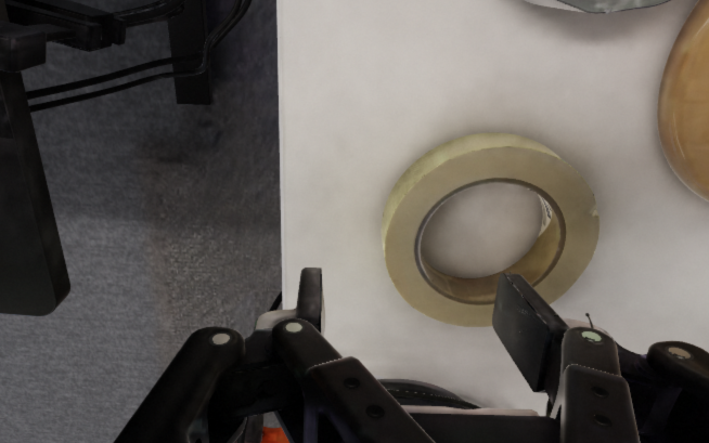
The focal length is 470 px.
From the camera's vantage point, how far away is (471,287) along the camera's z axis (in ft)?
0.984

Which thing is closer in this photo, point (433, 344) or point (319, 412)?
point (319, 412)

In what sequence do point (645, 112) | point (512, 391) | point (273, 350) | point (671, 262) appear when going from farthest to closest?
point (512, 391)
point (671, 262)
point (645, 112)
point (273, 350)

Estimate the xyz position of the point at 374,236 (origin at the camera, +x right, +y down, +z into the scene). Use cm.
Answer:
(1.1, 1.0, 29.4)

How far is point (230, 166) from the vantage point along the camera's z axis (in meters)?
1.041

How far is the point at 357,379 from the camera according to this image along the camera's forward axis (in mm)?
95

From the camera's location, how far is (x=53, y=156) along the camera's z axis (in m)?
1.014

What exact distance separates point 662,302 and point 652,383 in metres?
0.240

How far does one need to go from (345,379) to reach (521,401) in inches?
12.33

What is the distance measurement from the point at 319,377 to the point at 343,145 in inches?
7.35

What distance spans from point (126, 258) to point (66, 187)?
22.2 cm

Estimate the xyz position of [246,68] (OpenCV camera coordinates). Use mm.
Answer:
(-225, -314, 946)

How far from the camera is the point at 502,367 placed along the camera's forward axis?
1.138ft

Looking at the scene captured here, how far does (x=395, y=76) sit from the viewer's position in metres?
0.250

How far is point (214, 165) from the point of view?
3.406 feet

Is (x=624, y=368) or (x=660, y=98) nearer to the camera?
(x=624, y=368)

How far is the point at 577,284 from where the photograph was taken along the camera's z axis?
315 millimetres
